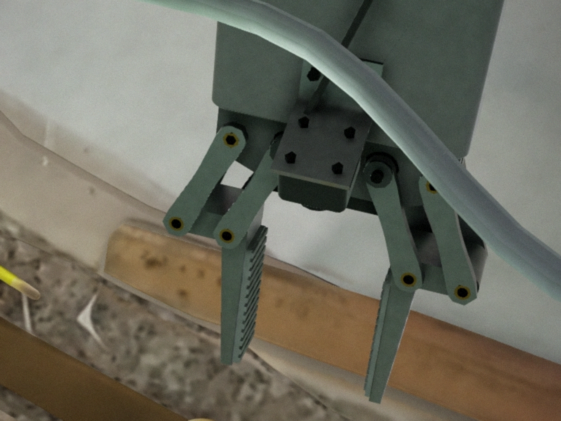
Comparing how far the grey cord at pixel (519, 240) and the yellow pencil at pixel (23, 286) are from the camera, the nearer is the grey cord.
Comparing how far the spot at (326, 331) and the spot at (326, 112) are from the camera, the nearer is the spot at (326, 112).
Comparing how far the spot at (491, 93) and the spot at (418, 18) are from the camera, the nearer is the spot at (418, 18).
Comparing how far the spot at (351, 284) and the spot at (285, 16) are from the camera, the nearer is the spot at (285, 16).
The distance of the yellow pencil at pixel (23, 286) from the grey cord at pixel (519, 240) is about 41.1cm.
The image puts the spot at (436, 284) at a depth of 47.9cm.
